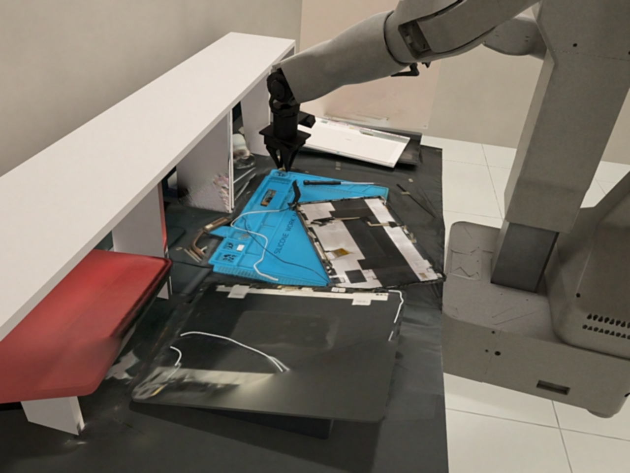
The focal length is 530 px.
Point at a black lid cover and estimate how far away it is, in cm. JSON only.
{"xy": [357, 335], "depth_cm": 77.3}
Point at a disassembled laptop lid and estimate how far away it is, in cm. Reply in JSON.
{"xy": [360, 245], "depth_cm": 109.0}
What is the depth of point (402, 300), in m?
0.817
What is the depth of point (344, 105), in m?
1.635
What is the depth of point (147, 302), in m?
0.774
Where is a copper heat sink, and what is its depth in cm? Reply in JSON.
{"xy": [222, 222], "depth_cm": 111.5}
